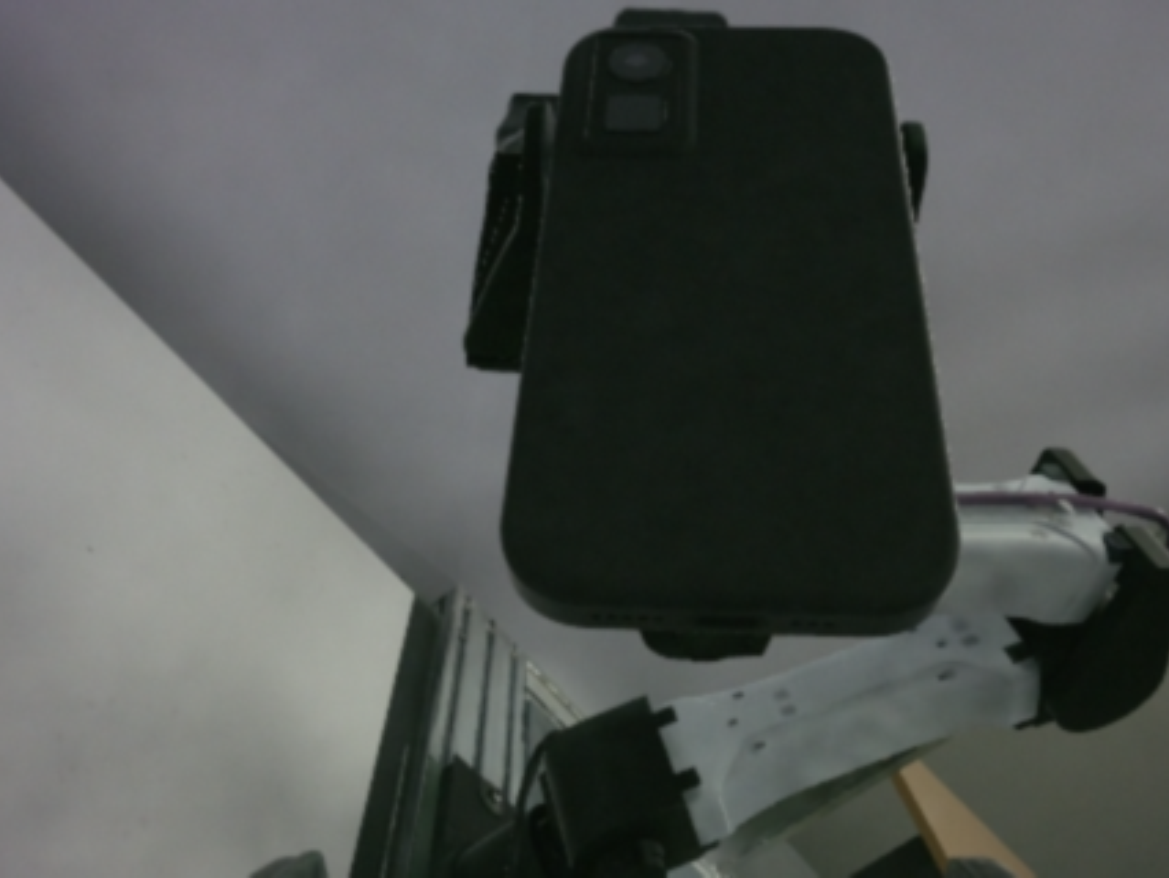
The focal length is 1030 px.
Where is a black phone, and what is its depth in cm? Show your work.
Position in the image: (747, 347)
Opposite edges: (527, 326), (929, 334)
Span in pixels = sqrt((929 - 527)^2 + (334 - 326)^2) = 402 px
True span: about 7.4 cm
Depth = focal length * true span / span in pixels = 1030 * 7.4 / 402 = 19.0 cm
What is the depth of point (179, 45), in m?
0.68
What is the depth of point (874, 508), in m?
0.17
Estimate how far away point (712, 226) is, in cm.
20.6
